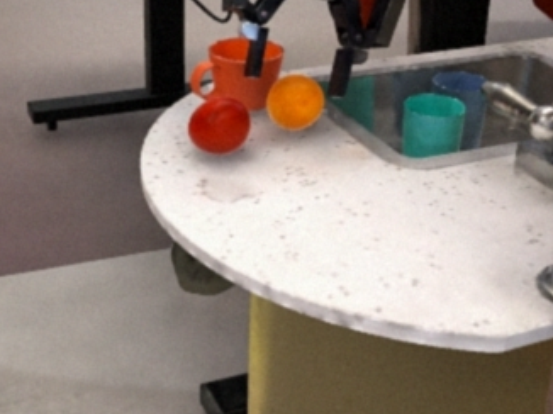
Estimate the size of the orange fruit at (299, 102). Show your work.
Real size ~ 4.1 cm
Opposite edges: (266, 102), (323, 102)
Size in the image = 323 - 266 = 57 px
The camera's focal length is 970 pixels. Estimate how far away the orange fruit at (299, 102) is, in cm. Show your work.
Depth = focal length * real size / size in the image = 970 * 4.1 / 57 = 69.8 cm
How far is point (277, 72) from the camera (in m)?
0.738
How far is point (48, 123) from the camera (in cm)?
205.7
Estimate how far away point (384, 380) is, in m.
0.689
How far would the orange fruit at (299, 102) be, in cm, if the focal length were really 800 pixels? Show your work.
Depth = focal length * real size / size in the image = 800 * 4.1 / 57 = 57.5 cm
